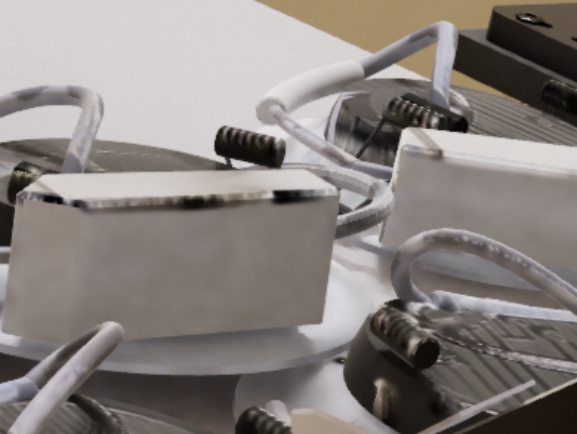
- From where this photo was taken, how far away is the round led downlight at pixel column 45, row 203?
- Roughly 60.8 centimeters
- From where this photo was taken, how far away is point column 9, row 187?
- Roughly 64.0 centimeters
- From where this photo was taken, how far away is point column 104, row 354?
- Roughly 54.5 centimeters
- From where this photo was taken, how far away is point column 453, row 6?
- Roughly 145.8 centimeters
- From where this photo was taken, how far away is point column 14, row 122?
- Roughly 80.8 centimeters
